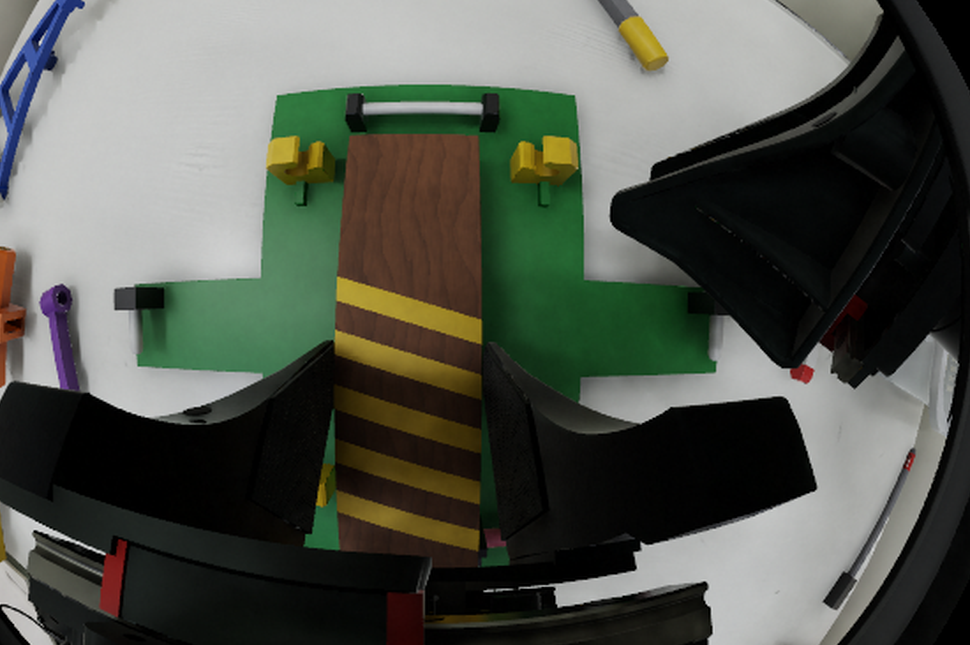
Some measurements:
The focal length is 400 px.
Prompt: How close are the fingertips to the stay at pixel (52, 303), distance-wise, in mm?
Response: I estimate 244 millimetres.

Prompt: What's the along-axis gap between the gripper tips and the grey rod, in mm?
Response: 179 millimetres ahead.

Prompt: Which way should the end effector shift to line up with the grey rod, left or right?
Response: Right, as far as I can tell.

